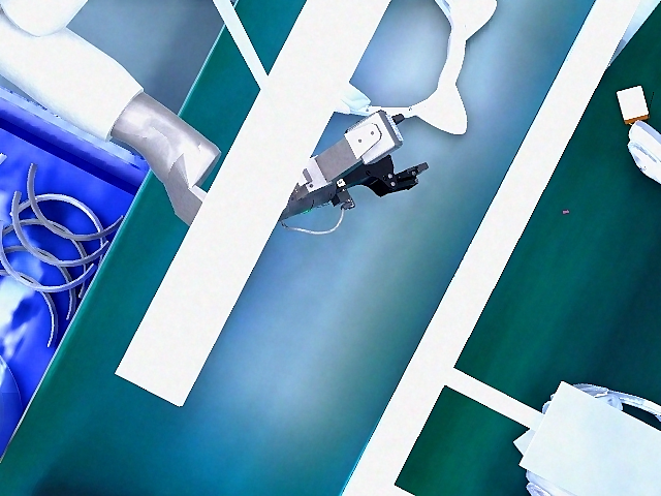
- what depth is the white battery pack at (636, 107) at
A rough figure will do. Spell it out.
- Three hundred nine centimetres
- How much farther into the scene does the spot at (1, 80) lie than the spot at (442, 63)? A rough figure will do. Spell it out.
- Seventy-five centimetres
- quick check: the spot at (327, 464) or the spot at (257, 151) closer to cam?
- The spot at (257, 151)
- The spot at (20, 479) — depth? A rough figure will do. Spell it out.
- Three hundred nine centimetres
